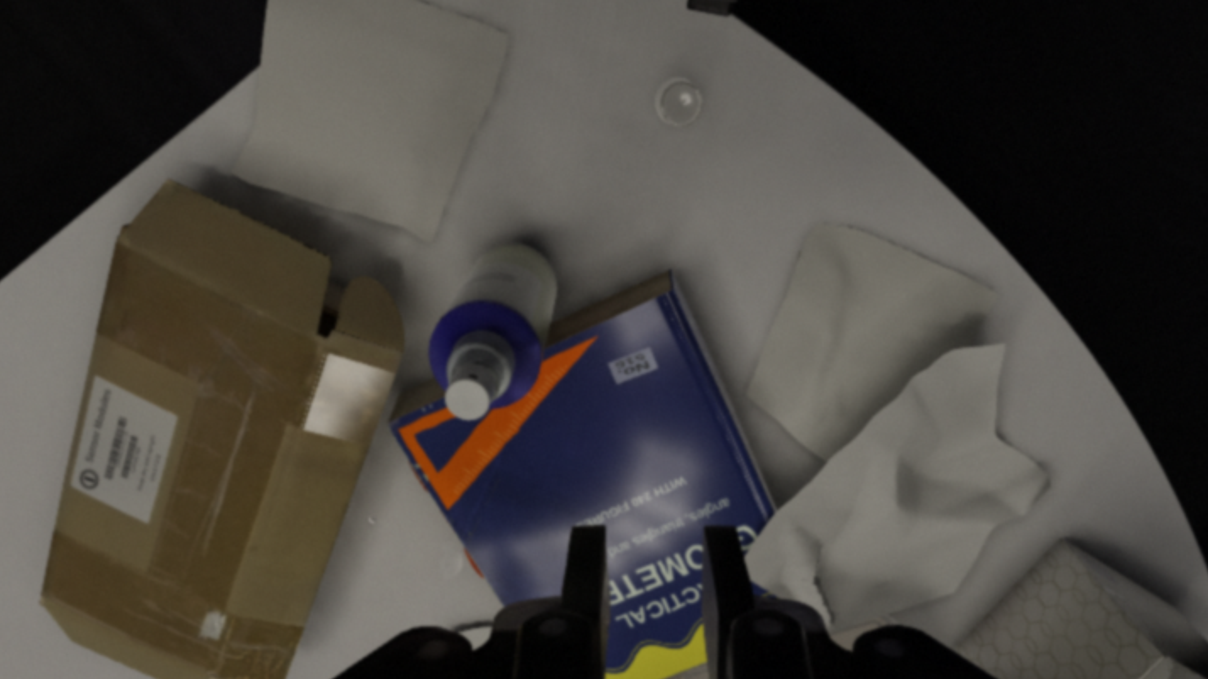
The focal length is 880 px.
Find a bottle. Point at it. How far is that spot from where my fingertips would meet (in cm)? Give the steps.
Where the fingertips would meet: pixel (653, 564), depth ~ 18.6 cm
Bottle: pixel (494, 353), depth ~ 37.2 cm
Ahead = object depth - fingertip depth = 37.2 - 18.6 = 18.6 cm
Right of the fingertips ~ -6.3 cm
Down from the fingertips ~ -7.0 cm
Straight-line distance = sqrt(ahead**2 + right**2 + down**2) = sqrt(18.6**2 + (-6.3)**2 + (-7.0)**2) = 20.8 cm
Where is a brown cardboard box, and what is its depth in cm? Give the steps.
Pixel: (173, 476)
Edges: (81, 401), (349, 498)
Size in pixels = sqrt((349 - 81)**2 + (498 - 401)**2) = 285 px
True size ~ 15.7 cm
Distance = focal length * true size / size in pixels = 880 * 15.7 / 285 = 48.5 cm
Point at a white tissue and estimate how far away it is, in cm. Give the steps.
Pixel: (391, 138)
Edges: (260, 66), (471, 134)
Size in pixels = sqrt((471 - 260)**2 + (134 - 66)**2) = 222 px
True size ~ 11.4 cm
Distance = focal length * true size / size in pixels = 880 * 11.4 / 222 = 45.2 cm
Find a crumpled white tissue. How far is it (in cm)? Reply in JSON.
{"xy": [890, 534], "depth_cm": 57.1}
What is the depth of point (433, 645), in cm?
13.5
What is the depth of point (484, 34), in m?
0.46
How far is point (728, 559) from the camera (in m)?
0.17
